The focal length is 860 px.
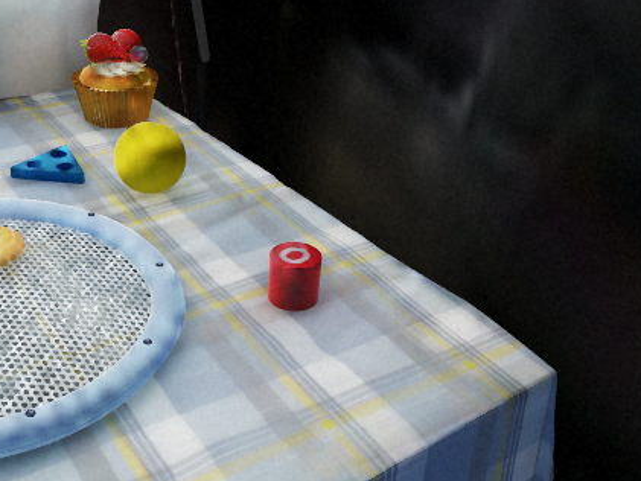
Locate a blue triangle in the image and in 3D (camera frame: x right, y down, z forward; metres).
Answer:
(57, 162), at (-0.189, -0.056, 0.608)

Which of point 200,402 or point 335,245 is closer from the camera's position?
point 200,402

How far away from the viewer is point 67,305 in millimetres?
458

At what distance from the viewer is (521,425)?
1.478 feet

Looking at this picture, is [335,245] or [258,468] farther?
[335,245]

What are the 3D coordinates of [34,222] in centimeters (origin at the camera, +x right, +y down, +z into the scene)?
(-17.9, -1.1, 52.9)

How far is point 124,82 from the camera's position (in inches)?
26.33

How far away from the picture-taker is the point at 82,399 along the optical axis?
1.260ft

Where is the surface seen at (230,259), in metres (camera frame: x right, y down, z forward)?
(-0.055, 0.012, 0.527)

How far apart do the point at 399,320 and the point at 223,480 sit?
154mm

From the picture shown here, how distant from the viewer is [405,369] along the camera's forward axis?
0.446 metres

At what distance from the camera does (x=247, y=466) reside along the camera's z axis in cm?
37.8

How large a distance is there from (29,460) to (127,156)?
0.249 metres

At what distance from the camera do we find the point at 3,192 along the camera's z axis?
0.581 m

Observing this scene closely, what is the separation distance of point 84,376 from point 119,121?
1.053 feet

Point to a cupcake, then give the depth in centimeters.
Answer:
[124, 79], 66.9 centimeters

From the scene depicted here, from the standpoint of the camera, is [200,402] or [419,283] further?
[419,283]

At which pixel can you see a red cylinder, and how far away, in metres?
(283, 283), 0.475 metres

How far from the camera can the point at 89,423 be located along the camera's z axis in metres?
0.386

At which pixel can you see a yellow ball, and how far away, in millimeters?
(160, 165), 569 millimeters

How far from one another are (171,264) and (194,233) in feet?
0.137

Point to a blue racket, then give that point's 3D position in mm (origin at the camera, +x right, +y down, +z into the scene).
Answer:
[63,410], at (-114, 75, 377)
